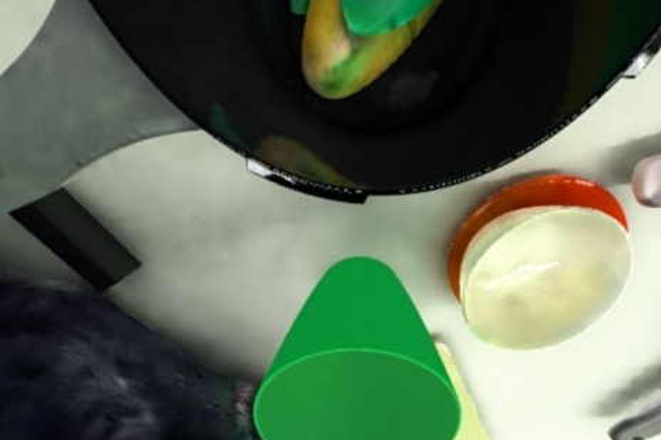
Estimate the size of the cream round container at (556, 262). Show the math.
True size ≈ 8.4 cm
Edges: (460, 279), (629, 279)
Apparent size = 629 - 460 = 169 px
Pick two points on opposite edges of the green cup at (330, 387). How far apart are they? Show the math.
True size ≈ 7.5 cm
Edges: (256, 425), (431, 338)
Apparent size = √((431 - 256)² + (425 - 338)²) = 195 px
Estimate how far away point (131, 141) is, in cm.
6.7
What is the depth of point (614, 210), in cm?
14.3
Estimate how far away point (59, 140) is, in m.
0.066
